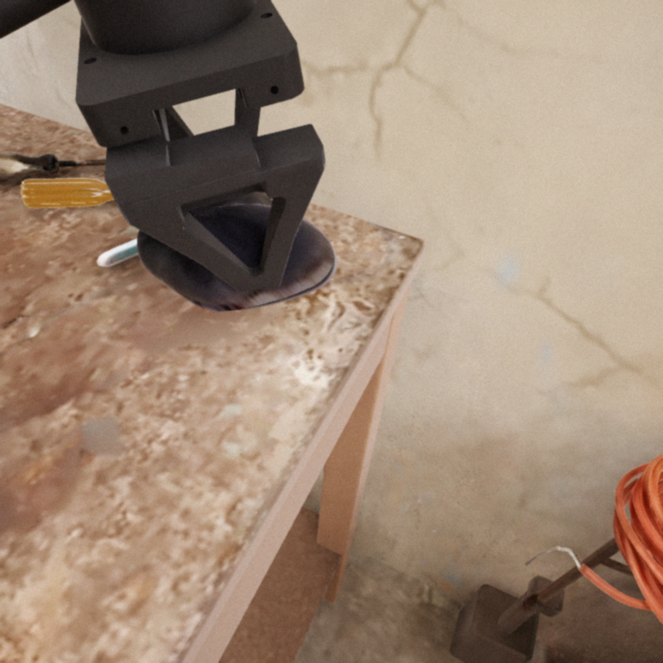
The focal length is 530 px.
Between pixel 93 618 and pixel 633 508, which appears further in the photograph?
pixel 633 508

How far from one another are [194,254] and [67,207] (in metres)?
0.195

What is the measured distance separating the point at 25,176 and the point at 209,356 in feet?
0.696

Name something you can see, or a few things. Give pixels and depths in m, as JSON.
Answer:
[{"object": "orange handled screwdriver", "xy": [45, 197], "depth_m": 0.325}, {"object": "white slender utensil", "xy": [113, 254], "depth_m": 0.301}, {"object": "orange cable coil", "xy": [647, 521], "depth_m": 0.330}]

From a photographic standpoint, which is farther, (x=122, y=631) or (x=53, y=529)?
(x=53, y=529)

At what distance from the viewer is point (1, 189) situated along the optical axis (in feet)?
1.148

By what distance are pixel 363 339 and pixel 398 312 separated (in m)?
0.086

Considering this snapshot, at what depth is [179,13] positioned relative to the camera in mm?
156

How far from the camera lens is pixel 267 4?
0.576 feet

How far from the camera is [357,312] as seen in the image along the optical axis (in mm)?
292

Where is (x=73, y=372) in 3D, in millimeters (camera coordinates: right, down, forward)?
(-123, 20, 254)

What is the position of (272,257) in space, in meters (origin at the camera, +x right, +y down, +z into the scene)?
(-0.024, -0.030, 0.213)

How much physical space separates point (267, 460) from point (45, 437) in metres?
0.097

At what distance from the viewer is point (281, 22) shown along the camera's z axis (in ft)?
0.539

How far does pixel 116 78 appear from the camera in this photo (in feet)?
0.507

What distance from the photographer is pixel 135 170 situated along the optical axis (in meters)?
0.156

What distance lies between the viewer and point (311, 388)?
25.6 centimetres

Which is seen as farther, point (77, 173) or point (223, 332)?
point (77, 173)
